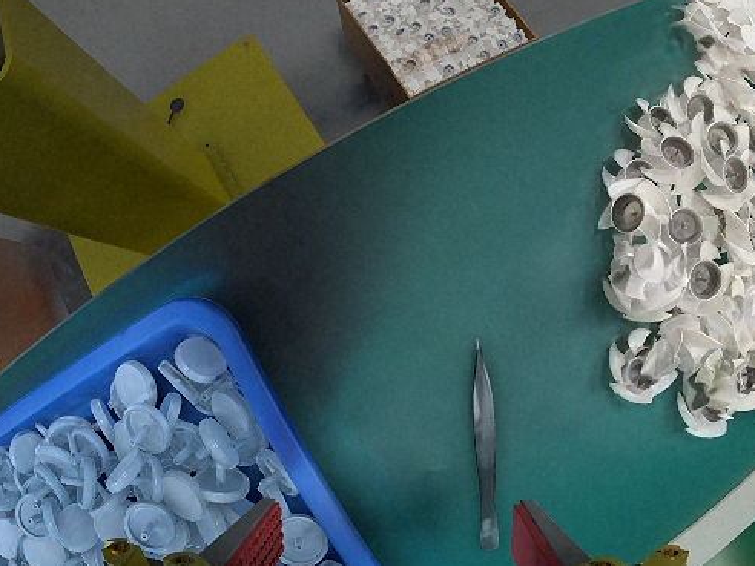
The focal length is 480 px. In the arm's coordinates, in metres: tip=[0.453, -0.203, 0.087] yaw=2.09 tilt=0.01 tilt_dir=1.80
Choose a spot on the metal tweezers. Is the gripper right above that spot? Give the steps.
Metal tweezers: at (487, 447)
Spot straight below the gripper: (400, 453)
Error right in the image ~ 0.051 m
Error up in the image ~ 0.004 m
Image right, in the arm's axes = (cos(yaw), sin(yaw)) = (cos(2.09), sin(2.09)) = (-0.496, 0.868)
Image up, in the arm's axes = (-sin(yaw), cos(yaw)) = (-0.868, -0.496)
Move = error right * image right + error up * image up = 0.051 * (-0.496, 0.868) + 0.004 * (-0.868, -0.496) = (-0.029, 0.042) m
Target = tip + move = (0.453, -0.203) + (-0.029, 0.042) = (0.424, -0.161) m
Length of the move = sqrt((-0.029)**2 + 0.042**2) = 0.051 m
Lined up (within 0.02 m)? 0.051 >= 0.02, so no
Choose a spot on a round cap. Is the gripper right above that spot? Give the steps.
Round cap: at (155, 425)
Spot straight below the gripper: (400, 453)
Error right in the image ~ -0.137 m
Error up in the image ~ 0.017 m
Image right, in the arm's axes = (cos(yaw), sin(yaw)) = (cos(2.09), sin(2.09)) = (-0.496, 0.868)
Image up, in the arm's axes = (-sin(yaw), cos(yaw)) = (-0.868, -0.496)
Move = error right * image right + error up * image up = -0.137 * (-0.496, 0.868) + 0.017 * (-0.868, -0.496) = (0.053, -0.127) m
Target = tip + move = (0.453, -0.203) + (0.053, -0.127) = (0.506, -0.330) m
Length of the move = sqrt(0.053**2 + (-0.127)**2) = 0.138 m
Lined up (within 0.02 m)? 0.138 >= 0.02, so no
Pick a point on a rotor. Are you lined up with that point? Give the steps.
Rotor: at (652, 264)
Spot straight below the gripper: (400, 453)
Error right in the image ~ 0.136 m
Error up in the image ~ 0.107 m
Image right, in the arm's axes = (cos(yaw), sin(yaw)) = (cos(2.09), sin(2.09)) = (-0.496, 0.868)
Image up, in the arm's axes = (-sin(yaw), cos(yaw)) = (-0.868, -0.496)
Move = error right * image right + error up * image up = 0.136 * (-0.496, 0.868) + 0.107 * (-0.868, -0.496) = (-0.160, 0.065) m
Target = tip + move = (0.453, -0.203) + (-0.160, 0.065) = (0.293, -0.138) m
Length of the move = sqrt((-0.160)**2 + 0.065**2) = 0.173 m
Lined up (within 0.02 m)? 0.173 >= 0.02, so no
